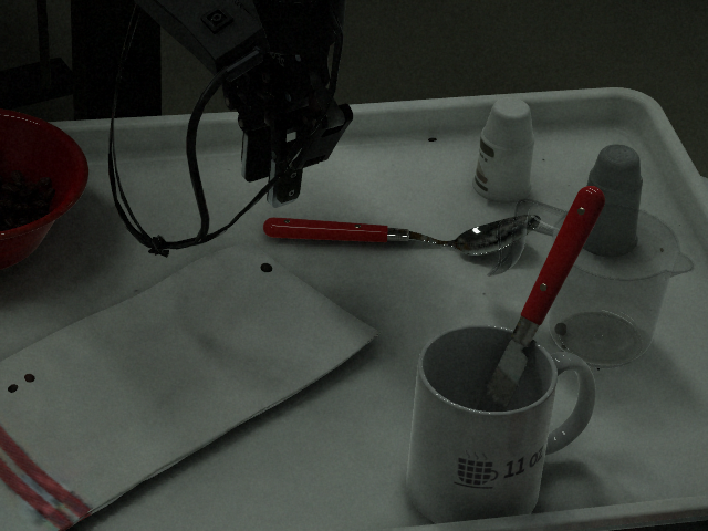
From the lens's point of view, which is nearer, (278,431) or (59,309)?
(278,431)

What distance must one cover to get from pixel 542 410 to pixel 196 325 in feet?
0.893

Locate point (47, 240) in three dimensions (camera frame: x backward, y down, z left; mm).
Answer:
(-1396, -17, 211)

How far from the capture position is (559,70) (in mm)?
3005

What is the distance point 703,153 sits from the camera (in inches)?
112.27

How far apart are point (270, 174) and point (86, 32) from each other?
45.9 centimetres

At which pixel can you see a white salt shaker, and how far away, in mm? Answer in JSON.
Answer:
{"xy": [505, 178], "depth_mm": 1452}

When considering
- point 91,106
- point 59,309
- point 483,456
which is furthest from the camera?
point 91,106

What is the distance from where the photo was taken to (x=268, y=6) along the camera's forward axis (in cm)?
122.4

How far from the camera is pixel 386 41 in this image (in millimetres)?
3040

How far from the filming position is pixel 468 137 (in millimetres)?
1527

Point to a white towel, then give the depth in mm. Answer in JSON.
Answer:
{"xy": [137, 412], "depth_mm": 1251}

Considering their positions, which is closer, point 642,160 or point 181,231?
point 181,231

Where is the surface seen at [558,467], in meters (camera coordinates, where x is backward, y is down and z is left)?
(-1.245, 0.124, -0.125)

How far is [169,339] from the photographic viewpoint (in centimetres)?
130.8

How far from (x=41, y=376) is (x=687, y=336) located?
0.427m

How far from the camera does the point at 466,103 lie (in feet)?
4.987

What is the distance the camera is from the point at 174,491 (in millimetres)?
1207

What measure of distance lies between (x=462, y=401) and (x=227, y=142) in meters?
0.350

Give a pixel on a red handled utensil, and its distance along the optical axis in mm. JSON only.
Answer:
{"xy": [531, 318], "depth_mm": 1183}
